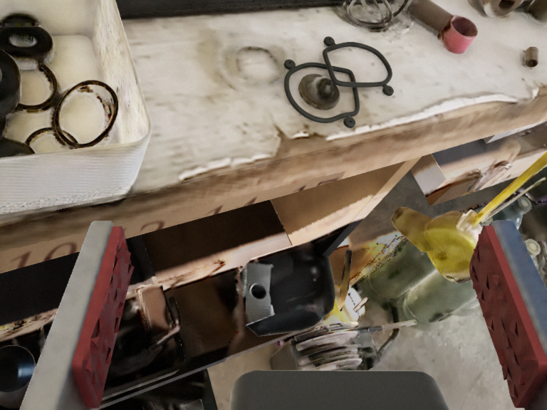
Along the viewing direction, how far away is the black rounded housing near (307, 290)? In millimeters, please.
647 millimeters.

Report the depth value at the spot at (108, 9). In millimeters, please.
234 millimeters.

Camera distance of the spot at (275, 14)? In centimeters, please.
31.3 centimeters.

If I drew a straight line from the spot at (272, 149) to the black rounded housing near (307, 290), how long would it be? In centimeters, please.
40.1 centimeters.

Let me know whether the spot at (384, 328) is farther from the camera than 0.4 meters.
Yes.

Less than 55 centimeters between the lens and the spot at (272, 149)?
Yes.

